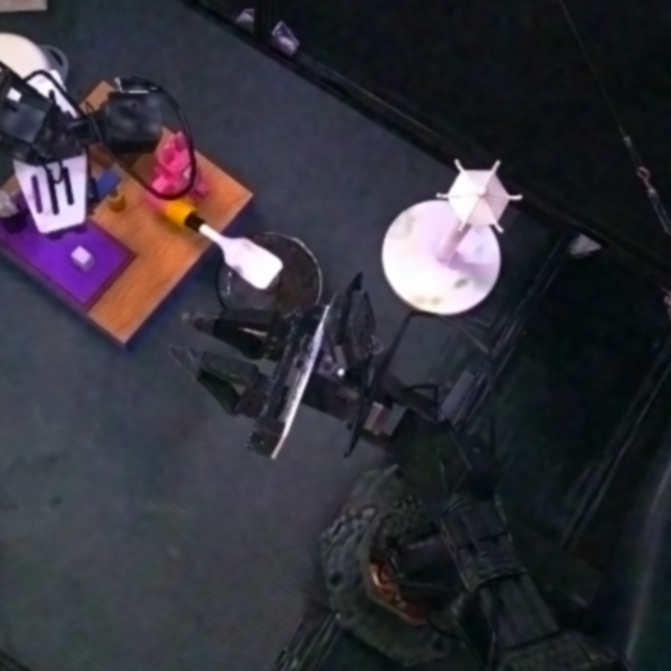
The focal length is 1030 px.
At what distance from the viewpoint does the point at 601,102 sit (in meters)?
0.998

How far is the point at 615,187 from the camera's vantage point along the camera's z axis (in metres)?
1.113

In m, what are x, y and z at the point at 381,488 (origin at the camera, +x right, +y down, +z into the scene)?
(0.050, 0.163, 1.097)

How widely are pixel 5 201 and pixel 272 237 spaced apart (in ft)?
0.932

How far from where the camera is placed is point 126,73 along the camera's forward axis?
1.226 metres

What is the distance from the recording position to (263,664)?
107.0 cm

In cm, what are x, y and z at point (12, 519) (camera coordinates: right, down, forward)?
(-34.0, 19.5, 108.5)

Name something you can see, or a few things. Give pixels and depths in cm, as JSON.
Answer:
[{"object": "mouse", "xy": [9, 217], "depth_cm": 107.2}, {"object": "turner", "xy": [239, 251], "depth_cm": 107.4}, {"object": "utensil stand", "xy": [444, 272], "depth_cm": 118.3}]

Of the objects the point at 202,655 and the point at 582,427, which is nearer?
the point at 202,655

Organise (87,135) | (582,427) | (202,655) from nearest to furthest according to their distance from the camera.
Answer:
1. (87,135)
2. (202,655)
3. (582,427)

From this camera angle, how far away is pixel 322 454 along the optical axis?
1.131 meters

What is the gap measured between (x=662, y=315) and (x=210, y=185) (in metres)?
0.548

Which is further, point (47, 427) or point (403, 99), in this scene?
point (403, 99)

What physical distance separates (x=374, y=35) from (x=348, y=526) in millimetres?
530

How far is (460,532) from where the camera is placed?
2.607 ft

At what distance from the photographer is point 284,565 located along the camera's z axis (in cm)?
109.8

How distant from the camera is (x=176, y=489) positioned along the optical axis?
110.8 centimetres

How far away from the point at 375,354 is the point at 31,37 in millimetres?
559
